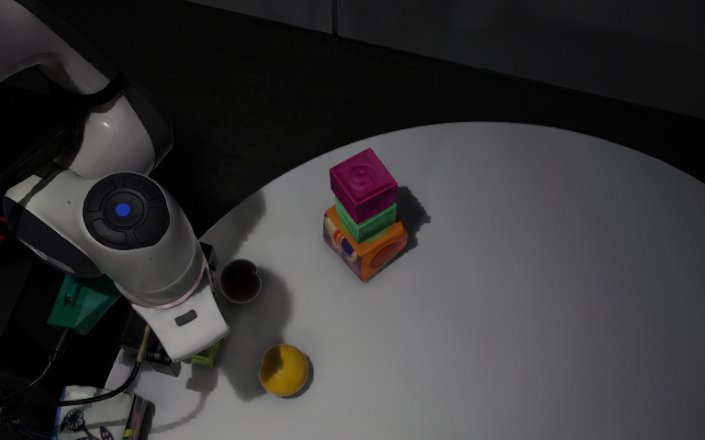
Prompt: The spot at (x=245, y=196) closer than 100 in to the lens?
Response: Yes

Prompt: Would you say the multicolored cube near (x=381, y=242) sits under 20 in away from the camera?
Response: No

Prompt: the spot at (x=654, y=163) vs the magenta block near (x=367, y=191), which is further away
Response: The spot at (x=654, y=163)

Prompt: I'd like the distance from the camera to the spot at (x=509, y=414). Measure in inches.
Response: 44.5 in

